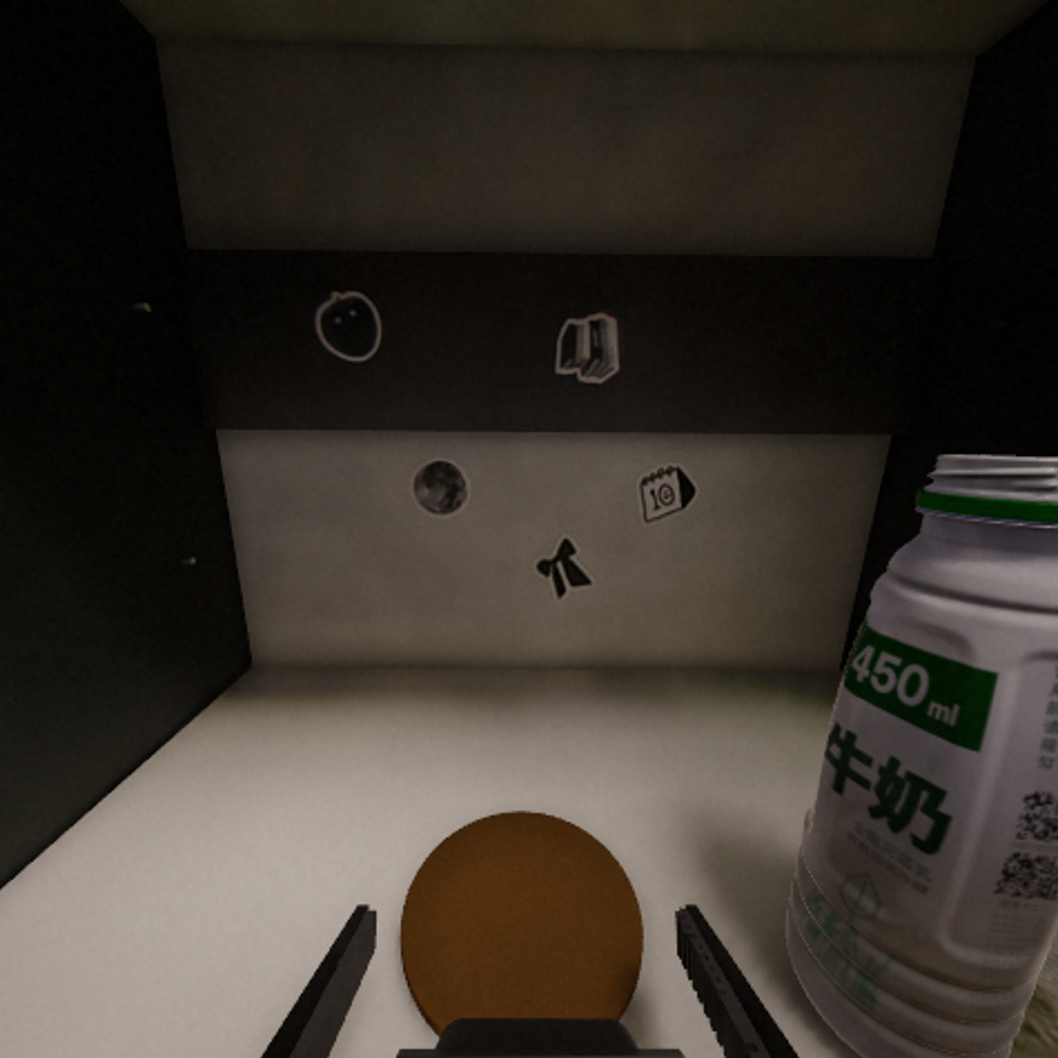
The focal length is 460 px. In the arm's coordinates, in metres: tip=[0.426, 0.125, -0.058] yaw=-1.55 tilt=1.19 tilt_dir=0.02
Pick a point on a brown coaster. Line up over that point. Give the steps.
Brown coaster: at (464, 945)
Going straight down, the gripper lands at: (526, 1018)
Gap right in the image ≈ -0.023 m
Gap up in the image ≈ 0.022 m
Image right, in the arm's axes = (cos(yaw), sin(yaw)) = (cos(-1.55), sin(-1.55)) = (0.021, -1.000)
Image up, in the arm's axes = (-sin(yaw), cos(yaw)) = (1.000, 0.021)
Move = gap right * image right + gap up * image up = -0.023 * (0.021, -1.000) + 0.022 * (1.000, 0.021) = (0.022, 0.023) m
New position = tip + move = (0.426, 0.125) + (0.022, 0.023) = (0.448, 0.148) m
Distance to move = sqrt(0.022^2 + 0.023^2) = 0.032 m
Lined up before the move (within 0.02 m)? 0.032 >= 0.02, so no
